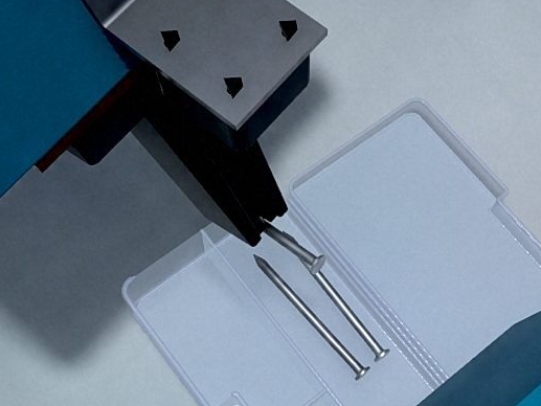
how far behind the spot at pixel (511,374), depth-wise, is the spot at pixel (521,148)?
a: 12 centimetres b: 19 centimetres
=> b
how far away is the long grey nail near (294,247) from the camera in this shot
a: 23 centimetres b: 6 centimetres c: 11 centimetres
=> a
If you stretched a string from the spot at pixel (521,148) straight to the long grey nail near (294,247), how long would it be?
a: 12 centimetres b: 44 centimetres c: 23 centimetres
=> a
